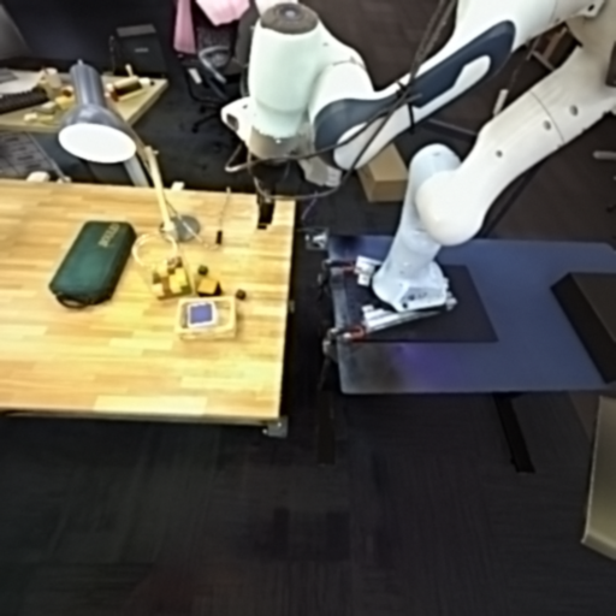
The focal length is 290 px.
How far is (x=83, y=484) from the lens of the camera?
1270mm

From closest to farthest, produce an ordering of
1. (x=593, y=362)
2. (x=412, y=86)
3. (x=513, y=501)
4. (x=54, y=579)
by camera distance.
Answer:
(x=412, y=86) → (x=593, y=362) → (x=54, y=579) → (x=513, y=501)

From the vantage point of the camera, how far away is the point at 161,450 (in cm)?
135.6

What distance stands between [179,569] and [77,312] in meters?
1.046

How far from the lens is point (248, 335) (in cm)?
89.9

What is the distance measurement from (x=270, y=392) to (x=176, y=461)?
2.814 feet

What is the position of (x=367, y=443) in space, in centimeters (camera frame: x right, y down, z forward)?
(28.7, 65.2, 142.0)

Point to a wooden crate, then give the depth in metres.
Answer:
(224,321), 0.916 metres

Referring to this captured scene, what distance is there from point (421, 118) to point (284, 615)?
1567 millimetres

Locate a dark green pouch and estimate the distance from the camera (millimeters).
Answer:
(84,276), 900 millimeters

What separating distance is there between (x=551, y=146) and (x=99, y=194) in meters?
1.467

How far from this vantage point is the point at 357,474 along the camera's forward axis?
1.346 metres

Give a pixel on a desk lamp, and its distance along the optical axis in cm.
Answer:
[80,135], 71.8 cm

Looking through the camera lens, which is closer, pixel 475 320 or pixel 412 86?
pixel 412 86

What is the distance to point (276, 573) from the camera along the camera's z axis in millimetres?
1148

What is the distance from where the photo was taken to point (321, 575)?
1151mm

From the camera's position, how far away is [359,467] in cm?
136.2

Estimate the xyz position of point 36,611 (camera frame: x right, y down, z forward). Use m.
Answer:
(-0.973, 1.089, 1.057)

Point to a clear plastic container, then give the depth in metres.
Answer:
[164, 277], 0.852 metres

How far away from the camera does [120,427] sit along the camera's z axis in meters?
1.398

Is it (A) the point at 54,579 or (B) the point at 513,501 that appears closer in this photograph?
(A) the point at 54,579
